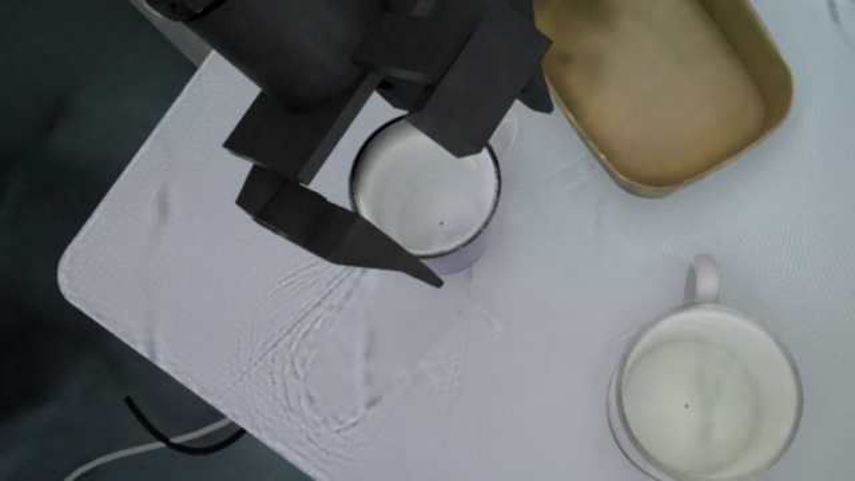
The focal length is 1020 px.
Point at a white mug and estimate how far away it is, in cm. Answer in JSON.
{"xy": [687, 414], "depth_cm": 55.6}
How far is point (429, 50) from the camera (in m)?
0.32
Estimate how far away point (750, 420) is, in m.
0.55
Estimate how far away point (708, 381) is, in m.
0.56
